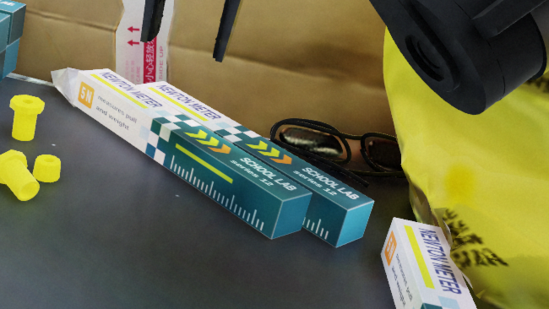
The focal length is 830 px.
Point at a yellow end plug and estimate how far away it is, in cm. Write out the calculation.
Position in the image: (17, 177)
Edge pixels: (2, 153), (25, 200)
Apparent span = sqrt((25 - 2)^2 + (200 - 153)^2) = 52 px
Physical span: about 3.4 cm
Depth = focal length * physical span / apparent span = 830 * 3.4 / 52 = 54.3 cm
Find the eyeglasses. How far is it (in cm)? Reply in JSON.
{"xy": [297, 144], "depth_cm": 67.6}
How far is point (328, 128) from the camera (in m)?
0.675
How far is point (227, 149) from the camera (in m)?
0.586
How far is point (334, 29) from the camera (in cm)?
68.1
